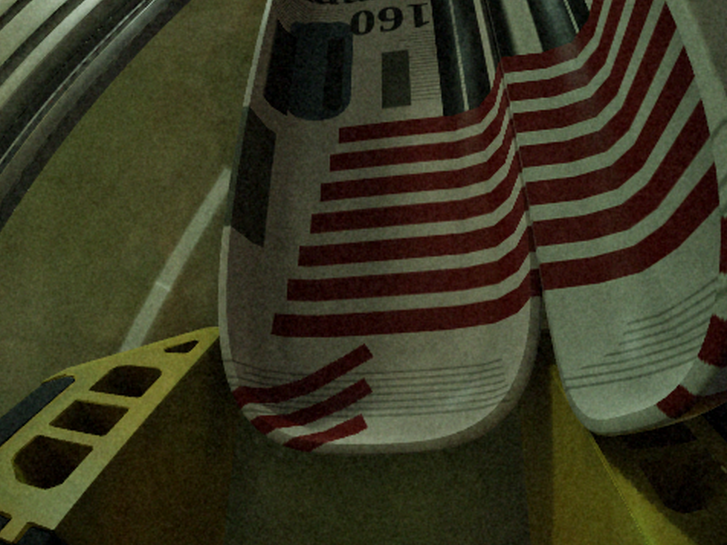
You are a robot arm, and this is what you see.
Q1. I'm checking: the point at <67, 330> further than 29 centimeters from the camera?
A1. Nope

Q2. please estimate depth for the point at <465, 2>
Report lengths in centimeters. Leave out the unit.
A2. 12.6

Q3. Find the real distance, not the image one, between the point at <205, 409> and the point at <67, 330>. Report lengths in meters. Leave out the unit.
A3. 0.063

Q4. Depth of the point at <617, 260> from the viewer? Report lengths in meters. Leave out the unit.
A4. 0.073

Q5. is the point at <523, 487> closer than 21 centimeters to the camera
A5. Yep

